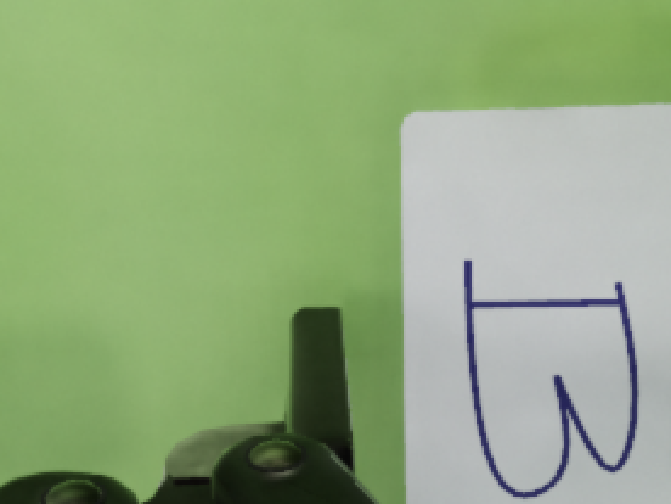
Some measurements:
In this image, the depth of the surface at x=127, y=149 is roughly 17 cm.
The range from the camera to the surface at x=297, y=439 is 12 cm.
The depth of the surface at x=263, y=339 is 18 cm.
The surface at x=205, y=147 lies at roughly 17 cm from the camera.
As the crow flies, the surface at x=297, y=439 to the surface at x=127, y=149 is 6 cm.
